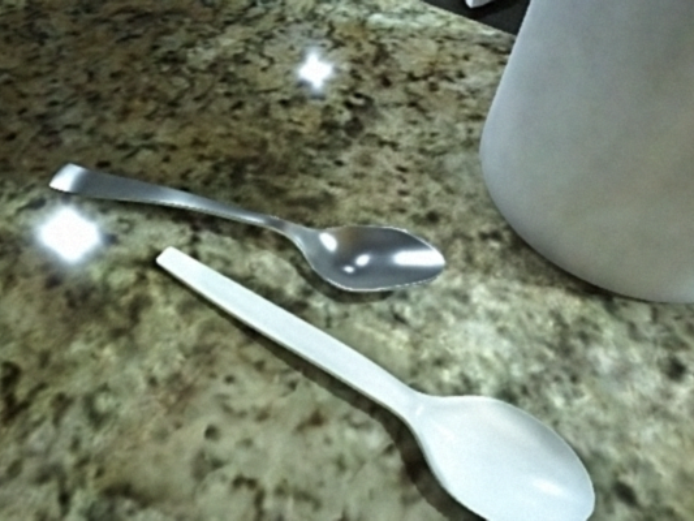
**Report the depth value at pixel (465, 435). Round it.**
around 17 cm

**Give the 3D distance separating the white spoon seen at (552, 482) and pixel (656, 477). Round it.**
around 4 cm

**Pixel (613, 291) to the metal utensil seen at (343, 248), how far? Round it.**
around 11 cm

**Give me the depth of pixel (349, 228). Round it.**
around 21 cm

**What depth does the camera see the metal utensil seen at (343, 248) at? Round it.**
around 21 cm

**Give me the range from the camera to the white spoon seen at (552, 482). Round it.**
around 16 cm

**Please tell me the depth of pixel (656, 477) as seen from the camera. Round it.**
around 17 cm

